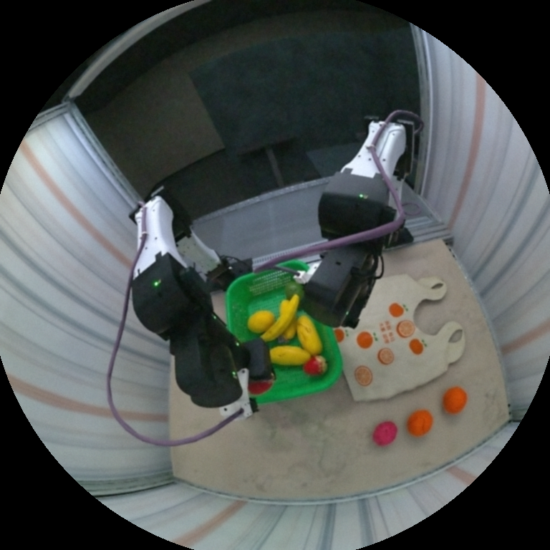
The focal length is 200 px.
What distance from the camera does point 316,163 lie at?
3.831ft

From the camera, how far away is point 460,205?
0.466 meters

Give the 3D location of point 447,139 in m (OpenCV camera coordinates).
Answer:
(0.610, -0.478, 0.382)

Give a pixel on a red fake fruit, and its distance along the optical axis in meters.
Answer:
(317, 365), 0.441 meters

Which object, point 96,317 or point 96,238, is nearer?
point 96,317

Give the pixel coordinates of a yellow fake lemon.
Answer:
[267, 321]

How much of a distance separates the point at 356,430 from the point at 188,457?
527 millimetres

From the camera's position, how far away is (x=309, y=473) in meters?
0.318

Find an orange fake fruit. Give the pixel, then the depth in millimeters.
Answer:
[416,428], 266 millimeters

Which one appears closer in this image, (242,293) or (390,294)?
(390,294)

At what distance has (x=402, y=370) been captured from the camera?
0.384 meters

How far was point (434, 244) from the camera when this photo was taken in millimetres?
560

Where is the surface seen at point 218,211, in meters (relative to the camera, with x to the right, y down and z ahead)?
(-0.334, -0.372, 1.088)

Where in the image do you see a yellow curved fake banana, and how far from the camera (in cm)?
(288, 314), 51.2 cm

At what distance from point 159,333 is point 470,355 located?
0.732 m

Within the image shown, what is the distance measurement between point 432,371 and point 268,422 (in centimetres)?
45.9

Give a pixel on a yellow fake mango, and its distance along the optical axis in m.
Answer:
[311, 339], 0.494 m

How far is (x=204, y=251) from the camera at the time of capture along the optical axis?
50.3 cm

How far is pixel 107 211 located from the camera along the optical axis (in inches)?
20.43

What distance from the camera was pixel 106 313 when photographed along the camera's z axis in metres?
0.463

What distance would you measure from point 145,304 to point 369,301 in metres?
0.537

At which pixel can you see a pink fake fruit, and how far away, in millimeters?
(386, 432), 295 millimeters

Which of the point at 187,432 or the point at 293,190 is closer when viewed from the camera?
the point at 187,432
